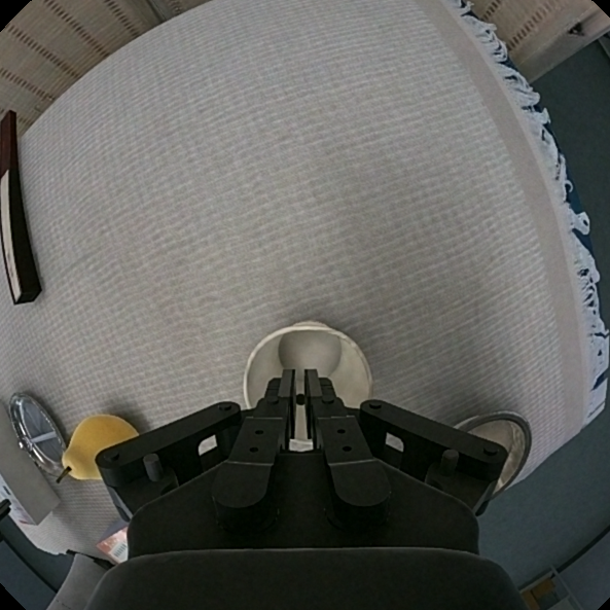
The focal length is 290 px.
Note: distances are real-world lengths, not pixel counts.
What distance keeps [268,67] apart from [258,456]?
0.995 ft

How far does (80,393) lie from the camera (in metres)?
0.26

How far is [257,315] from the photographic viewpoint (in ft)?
0.78

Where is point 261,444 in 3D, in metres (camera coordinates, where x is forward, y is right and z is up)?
(0.072, -0.012, -0.038)

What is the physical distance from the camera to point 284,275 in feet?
0.77

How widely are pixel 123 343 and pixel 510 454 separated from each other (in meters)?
0.43

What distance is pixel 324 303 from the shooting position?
0.24 metres

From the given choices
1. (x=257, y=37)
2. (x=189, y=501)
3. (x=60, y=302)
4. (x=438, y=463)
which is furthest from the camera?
(x=60, y=302)

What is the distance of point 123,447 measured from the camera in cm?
6.9

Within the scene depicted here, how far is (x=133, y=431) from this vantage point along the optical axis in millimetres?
238

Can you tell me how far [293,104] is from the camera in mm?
214

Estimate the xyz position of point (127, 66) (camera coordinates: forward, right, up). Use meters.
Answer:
(0.205, -0.210, 0.278)

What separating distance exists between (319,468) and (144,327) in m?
0.23

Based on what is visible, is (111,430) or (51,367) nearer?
(111,430)

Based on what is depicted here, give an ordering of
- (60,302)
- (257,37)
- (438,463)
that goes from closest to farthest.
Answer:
(438,463)
(257,37)
(60,302)

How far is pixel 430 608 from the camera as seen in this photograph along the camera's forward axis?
0.044ft

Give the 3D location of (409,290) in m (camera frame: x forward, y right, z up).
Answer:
(0.233, 0.089, 0.012)

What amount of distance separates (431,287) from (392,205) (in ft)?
0.26

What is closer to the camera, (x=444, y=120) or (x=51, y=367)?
(x=444, y=120)

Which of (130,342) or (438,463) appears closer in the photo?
(438,463)

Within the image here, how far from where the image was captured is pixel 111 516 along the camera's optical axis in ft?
0.94

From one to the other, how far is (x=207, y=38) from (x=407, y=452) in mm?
385

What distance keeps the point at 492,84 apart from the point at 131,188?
0.40 m
